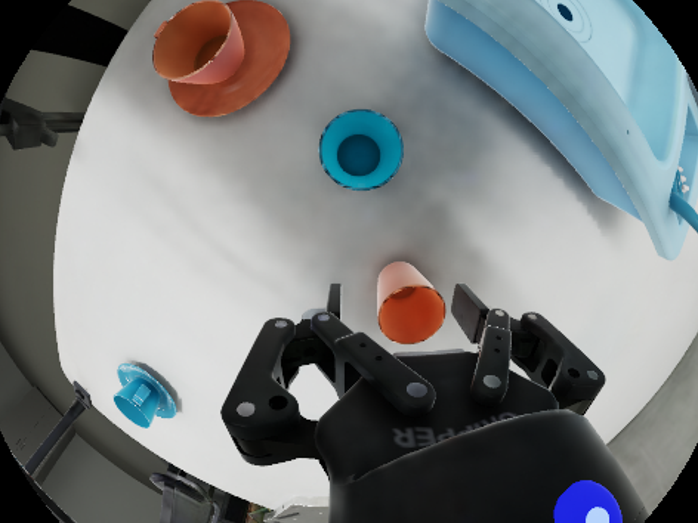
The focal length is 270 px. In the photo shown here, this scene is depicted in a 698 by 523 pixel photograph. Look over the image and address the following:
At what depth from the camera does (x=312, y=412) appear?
9.91 inches

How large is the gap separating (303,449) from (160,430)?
42.7cm

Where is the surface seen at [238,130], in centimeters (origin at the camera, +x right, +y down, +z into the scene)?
(-7.8, -9.3, 16.3)

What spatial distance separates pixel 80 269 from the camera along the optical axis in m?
0.200

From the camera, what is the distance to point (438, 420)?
0.064 m

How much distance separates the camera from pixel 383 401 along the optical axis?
0.073 m

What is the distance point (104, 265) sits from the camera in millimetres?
197

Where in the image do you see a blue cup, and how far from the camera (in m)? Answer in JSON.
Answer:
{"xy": [371, 148], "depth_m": 0.165}

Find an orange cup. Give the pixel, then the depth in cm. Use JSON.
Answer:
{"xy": [397, 308], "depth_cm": 19.0}

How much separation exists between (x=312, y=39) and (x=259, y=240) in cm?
15.3

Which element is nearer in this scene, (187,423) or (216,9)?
(216,9)

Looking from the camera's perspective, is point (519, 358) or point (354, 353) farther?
point (519, 358)

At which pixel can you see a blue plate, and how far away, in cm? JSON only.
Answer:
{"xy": [164, 405], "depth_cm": 25.6}

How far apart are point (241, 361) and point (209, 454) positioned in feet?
0.820

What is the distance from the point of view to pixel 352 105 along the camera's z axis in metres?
0.158

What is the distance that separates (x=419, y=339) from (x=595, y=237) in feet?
0.700

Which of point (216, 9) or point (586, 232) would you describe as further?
point (586, 232)

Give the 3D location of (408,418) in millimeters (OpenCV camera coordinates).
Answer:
(17, 45, 66)

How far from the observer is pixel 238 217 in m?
0.184

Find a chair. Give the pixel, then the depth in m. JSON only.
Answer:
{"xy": [187, 508], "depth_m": 0.860}

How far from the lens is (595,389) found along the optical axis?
0.201 ft
